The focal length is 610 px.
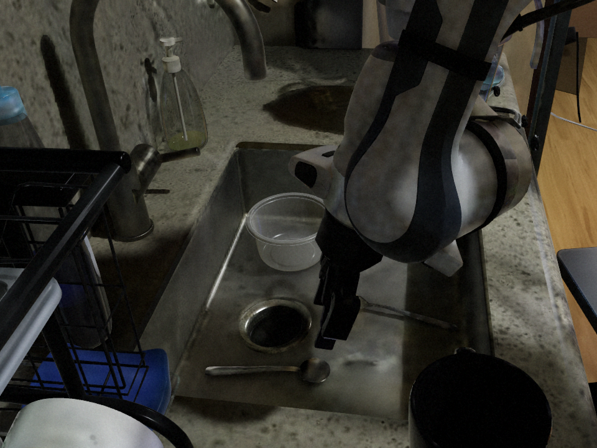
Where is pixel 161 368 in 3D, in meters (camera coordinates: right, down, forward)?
(-0.115, 0.122, 0.523)

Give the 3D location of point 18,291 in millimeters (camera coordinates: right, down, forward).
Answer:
(-101, 24, 226)

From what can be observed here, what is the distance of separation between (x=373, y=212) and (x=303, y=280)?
534 millimetres

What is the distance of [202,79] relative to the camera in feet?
3.98

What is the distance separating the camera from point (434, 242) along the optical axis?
441 millimetres

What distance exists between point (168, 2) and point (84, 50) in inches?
15.40

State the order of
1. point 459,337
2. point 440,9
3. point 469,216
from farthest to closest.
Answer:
point 459,337, point 469,216, point 440,9

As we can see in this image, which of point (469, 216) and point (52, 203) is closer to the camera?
point (52, 203)

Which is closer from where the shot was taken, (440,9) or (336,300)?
(440,9)

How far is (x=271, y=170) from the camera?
1.05 meters

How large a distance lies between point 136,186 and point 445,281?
48.1cm

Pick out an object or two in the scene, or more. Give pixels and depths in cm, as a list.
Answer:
- spoon (314, 373): 81.1 cm
- tap spout (93, 79): 70.1 cm
- glass soap dispenser (182, 120): 96.2 cm

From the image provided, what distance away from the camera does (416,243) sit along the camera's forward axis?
0.44 meters

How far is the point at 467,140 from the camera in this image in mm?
468

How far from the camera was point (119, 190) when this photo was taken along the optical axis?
77.4 centimetres

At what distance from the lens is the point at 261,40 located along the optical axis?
0.64 m

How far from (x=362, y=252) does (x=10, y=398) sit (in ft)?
1.11

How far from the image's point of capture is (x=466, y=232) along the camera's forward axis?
0.48 metres
